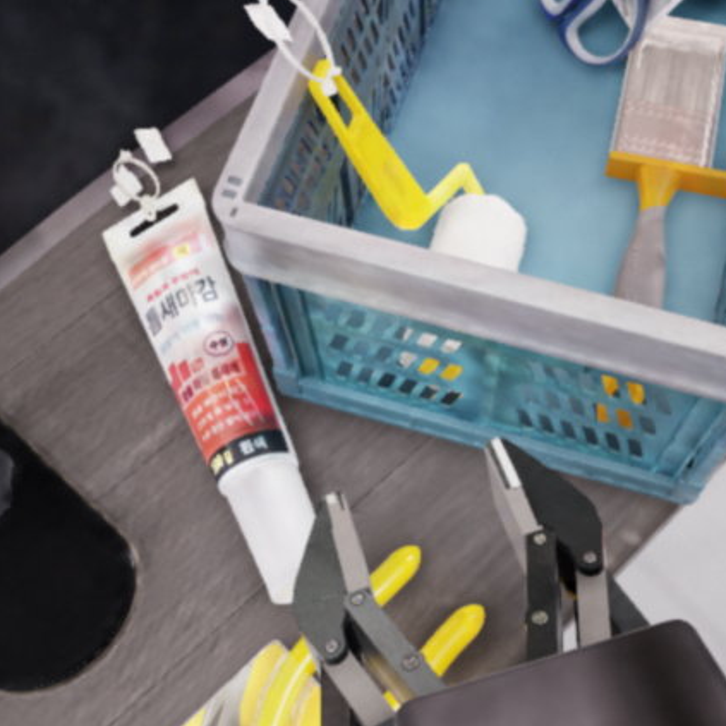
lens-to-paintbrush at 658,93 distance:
50.7 cm.
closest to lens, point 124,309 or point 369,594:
Point 369,594.
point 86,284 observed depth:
51.0 cm.
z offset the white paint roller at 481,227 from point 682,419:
8.2 cm.
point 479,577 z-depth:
43.7 cm.
